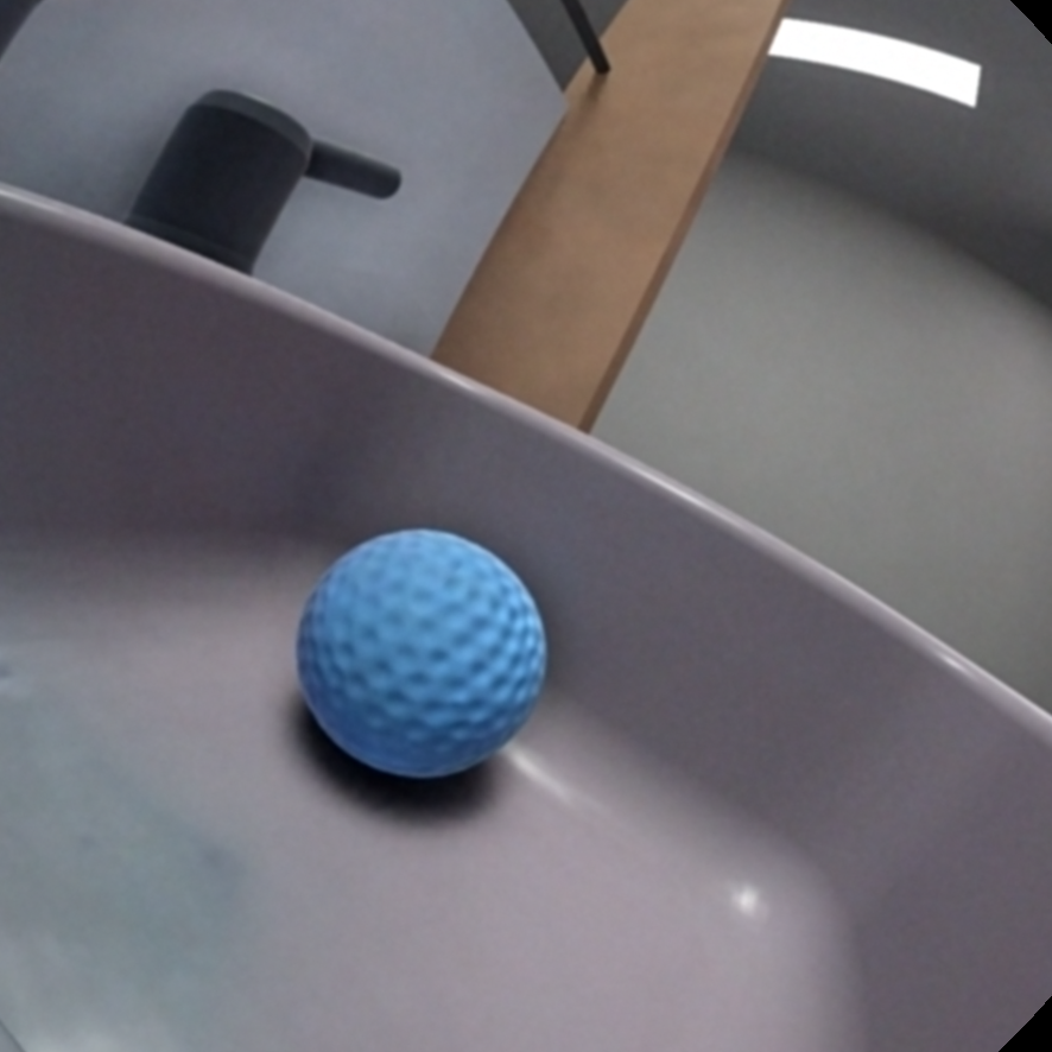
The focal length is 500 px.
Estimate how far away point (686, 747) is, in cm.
8.7
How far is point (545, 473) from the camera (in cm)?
10.5
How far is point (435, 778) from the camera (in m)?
0.081
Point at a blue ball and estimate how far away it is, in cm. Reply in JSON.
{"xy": [429, 645], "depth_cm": 6.2}
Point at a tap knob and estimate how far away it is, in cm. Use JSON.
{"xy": [239, 195], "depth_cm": 8.1}
